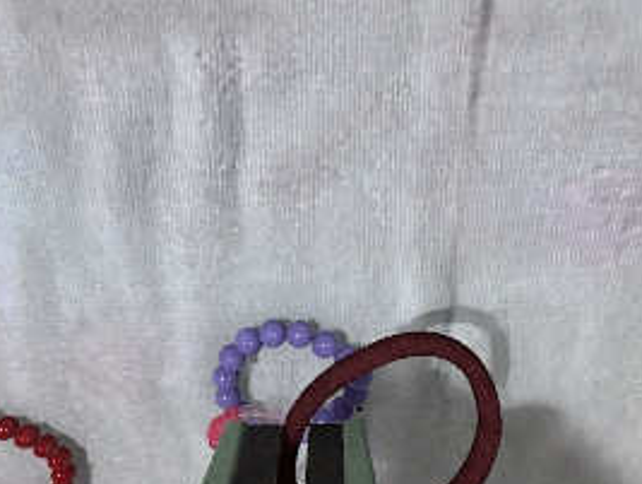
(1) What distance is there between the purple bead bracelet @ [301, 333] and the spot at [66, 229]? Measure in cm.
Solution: I'd say 8.2cm.
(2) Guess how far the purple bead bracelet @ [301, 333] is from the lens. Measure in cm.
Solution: Depth: 15.8cm.
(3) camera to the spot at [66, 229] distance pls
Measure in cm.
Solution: The spot at [66, 229] sits about 15.4cm away.
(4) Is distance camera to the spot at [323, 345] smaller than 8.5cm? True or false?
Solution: false
